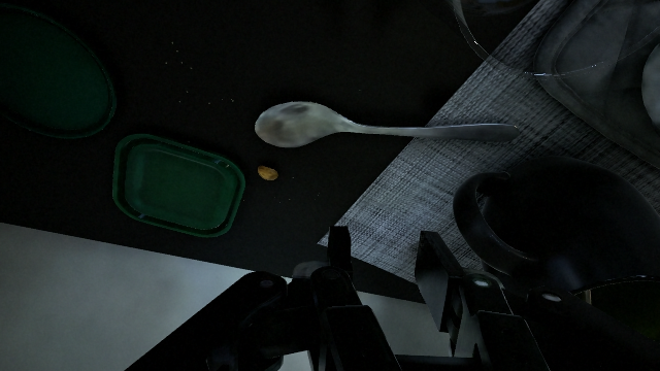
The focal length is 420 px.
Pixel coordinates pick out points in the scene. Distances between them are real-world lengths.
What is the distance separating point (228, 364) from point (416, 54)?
7.87 inches

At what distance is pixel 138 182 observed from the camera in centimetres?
30.6

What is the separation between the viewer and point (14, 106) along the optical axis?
0.868ft

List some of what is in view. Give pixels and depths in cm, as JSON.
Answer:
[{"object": "green rectangular lid", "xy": [207, 207], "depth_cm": 32.3}, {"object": "silver spoon", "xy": [283, 117], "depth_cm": 26.3}]

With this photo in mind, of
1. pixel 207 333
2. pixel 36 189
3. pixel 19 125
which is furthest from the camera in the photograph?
pixel 36 189

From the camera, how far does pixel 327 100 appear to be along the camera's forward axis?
10.31 inches

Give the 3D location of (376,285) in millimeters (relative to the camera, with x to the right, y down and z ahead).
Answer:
(44, 95, 394)

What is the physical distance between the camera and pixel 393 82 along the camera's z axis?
253 millimetres

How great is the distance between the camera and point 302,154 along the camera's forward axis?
0.29 meters

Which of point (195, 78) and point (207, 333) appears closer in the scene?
point (207, 333)

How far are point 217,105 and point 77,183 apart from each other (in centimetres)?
13.5

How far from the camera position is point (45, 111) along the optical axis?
26.7cm

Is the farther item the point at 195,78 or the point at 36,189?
the point at 36,189

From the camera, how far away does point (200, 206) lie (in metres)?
0.32

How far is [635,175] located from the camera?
0.976ft

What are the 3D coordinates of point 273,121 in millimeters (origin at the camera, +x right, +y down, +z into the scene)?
(-36, -41, 263)

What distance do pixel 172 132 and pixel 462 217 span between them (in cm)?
19.4

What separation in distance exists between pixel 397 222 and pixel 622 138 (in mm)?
160
